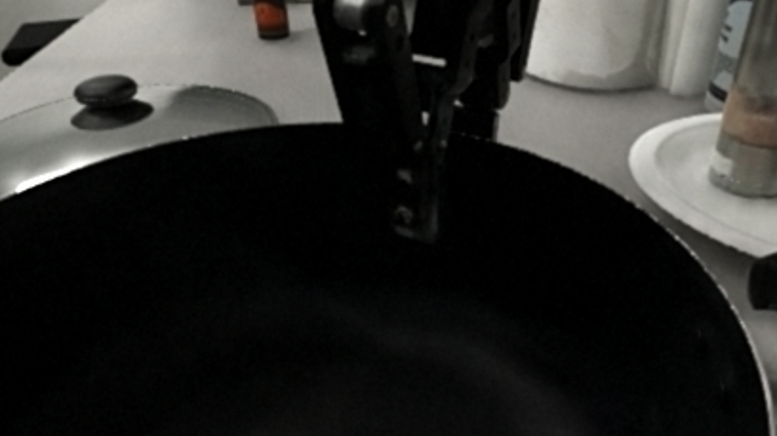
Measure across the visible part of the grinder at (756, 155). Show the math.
Actual size ≈ 7.0 cm
Edge pixels: (746, 197), (773, 95)
Apparent size = sqrt((773 - 746)^2 + (197 - 95)^2) = 106 px
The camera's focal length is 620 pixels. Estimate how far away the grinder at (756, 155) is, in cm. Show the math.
Distance = focal length * actual size / apparent size = 620 * 7.0 / 106 = 40.9 cm
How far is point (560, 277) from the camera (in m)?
0.251
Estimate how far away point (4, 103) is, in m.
0.603
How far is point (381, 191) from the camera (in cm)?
28.5
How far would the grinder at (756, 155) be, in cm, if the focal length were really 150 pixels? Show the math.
Distance = focal length * actual size / apparent size = 150 * 7.0 / 106 = 9.9 cm
